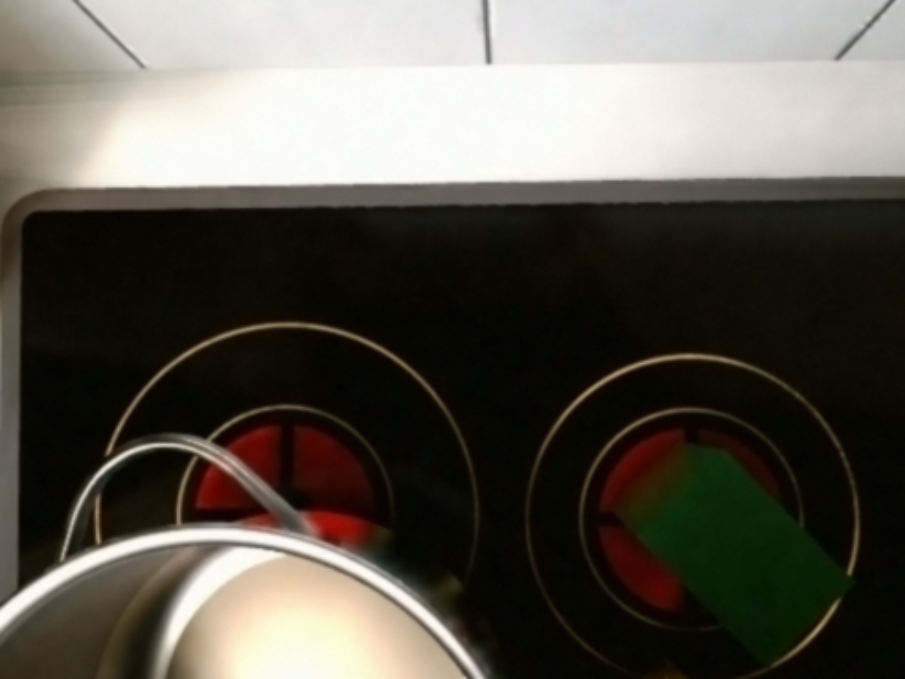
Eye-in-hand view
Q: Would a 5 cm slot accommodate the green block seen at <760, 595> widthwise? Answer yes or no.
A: yes
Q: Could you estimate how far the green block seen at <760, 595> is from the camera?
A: 11.4 cm
